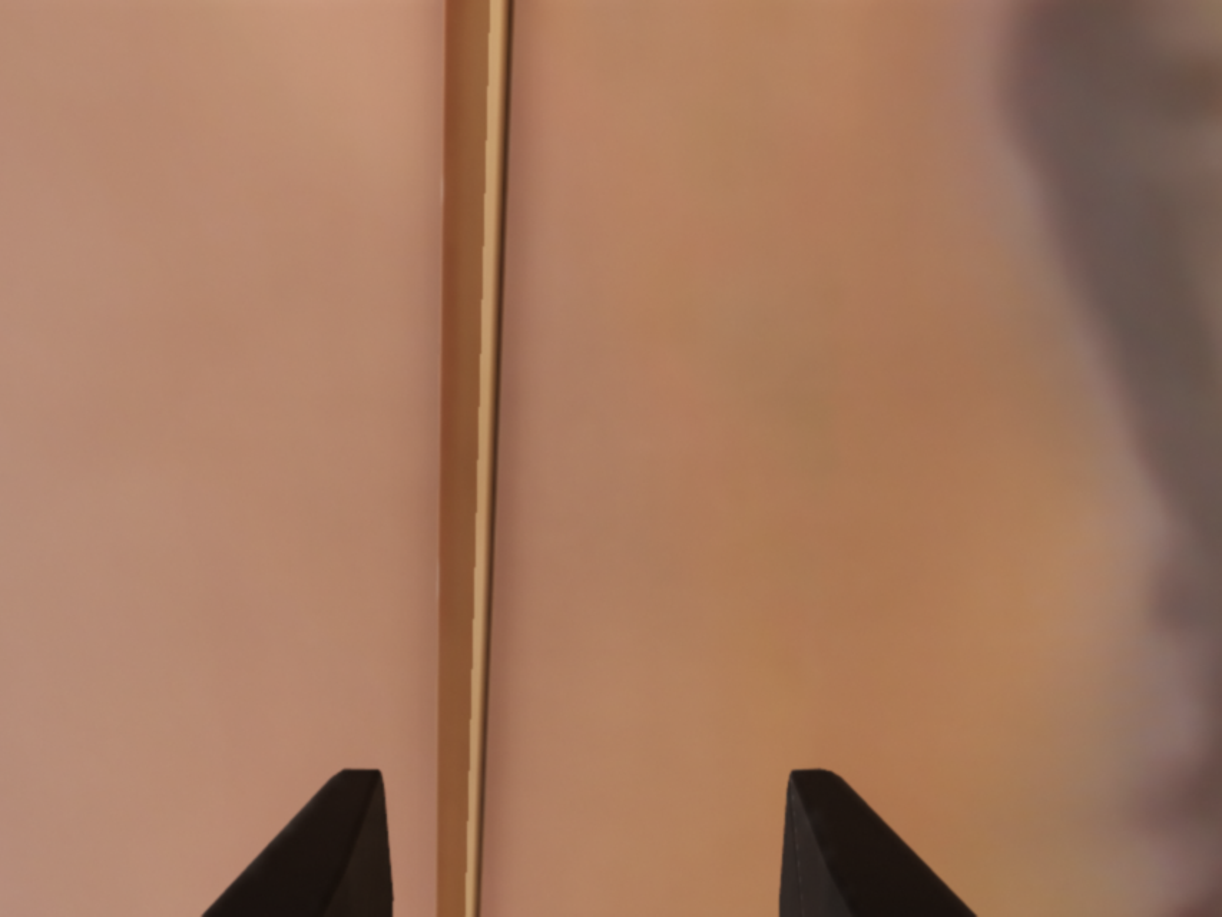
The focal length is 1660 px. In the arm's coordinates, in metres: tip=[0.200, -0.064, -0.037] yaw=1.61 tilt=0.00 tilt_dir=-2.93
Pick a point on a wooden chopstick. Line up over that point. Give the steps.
Wooden chopstick: pixel (492, 45)
Going straight down, the gripper lands at: (581, 510)
Offset right in the image ≈ -0.007 m
Offset up in the image ≈ 0.044 m
Image right, in the arm's axes = (cos(yaw), sin(yaw)) = (cos(1.61), sin(1.61)) = (-0.039, 0.999)
Image up, in the arm's axes = (-sin(yaw), cos(yaw)) = (-0.999, -0.039)
Move = offset right × image right + offset up × image up = -0.007 × (-0.039, 0.999) + 0.044 × (-0.999, -0.039) = (-0.044, -0.009) m
Target = tip + move = (0.200, -0.064) + (-0.044, -0.009) = (0.156, -0.073) m
Length of the move = √((-0.044)² + (-0.009)²) = 0.045 m
Already lined up (within 0.02 m)? 0.045 ≥ 0.02, so no
